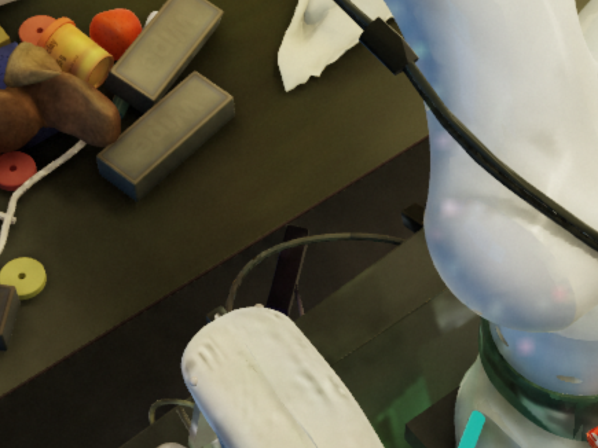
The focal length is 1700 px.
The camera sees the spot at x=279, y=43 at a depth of 1.58 m.
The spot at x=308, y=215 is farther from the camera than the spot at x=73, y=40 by 0.82 m.
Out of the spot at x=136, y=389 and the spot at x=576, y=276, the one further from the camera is the spot at x=136, y=389.
